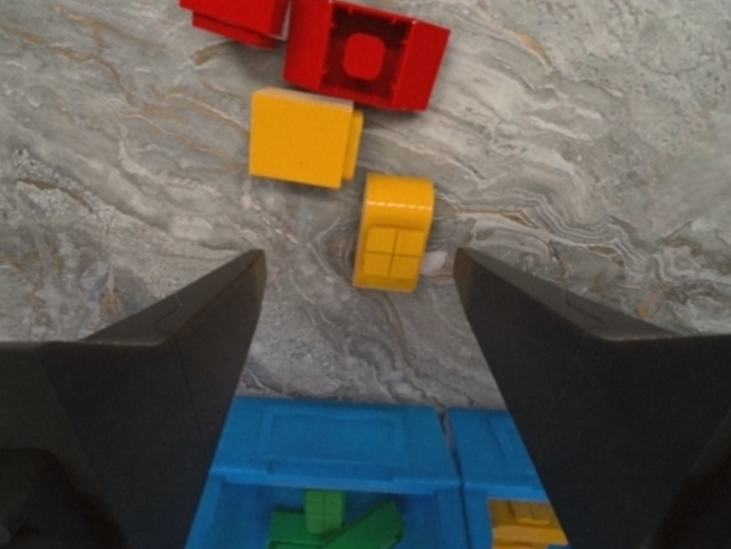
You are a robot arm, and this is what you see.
Give me the side offset to the yellow toy brick at pixel (287, 132), measured from the fingertips. Use inches.
left: 1.0 inches
Move the jaws to point at the red toy brick at pixel (343, 36): how far each way in inches?
left: 0.2 inches, up: 2.7 inches
Quick sanity check: is the green toy brick at pixel (361, 538) closer than 20 inches to the end effector tips?
yes
